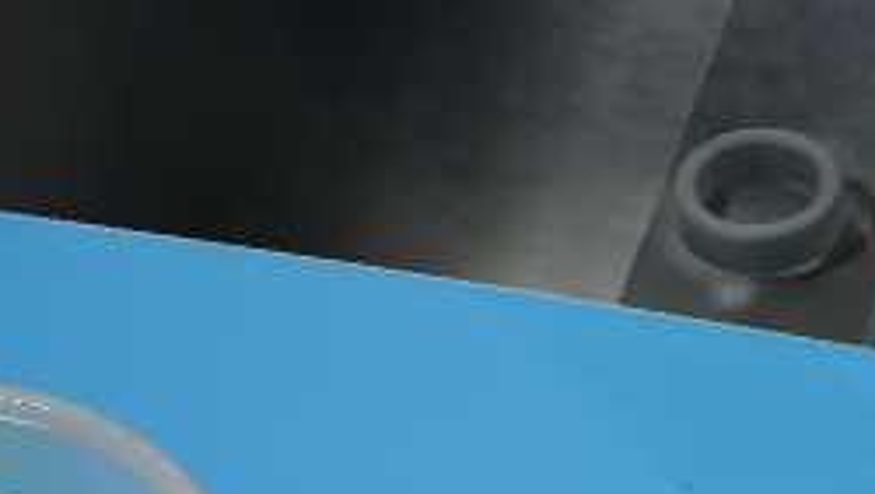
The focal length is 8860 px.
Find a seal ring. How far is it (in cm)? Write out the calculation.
Pixel: (705, 162)
Opposite edges: (676, 201), (843, 201)
Size in the image = 843 - 676 = 167 px
Physical size: about 2.2 cm
Depth = focal length * physical size / size in the image = 8860 * 2.2 / 167 = 116.7 cm
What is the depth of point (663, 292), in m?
1.139
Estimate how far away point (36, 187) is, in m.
1.094
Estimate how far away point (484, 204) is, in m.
1.148
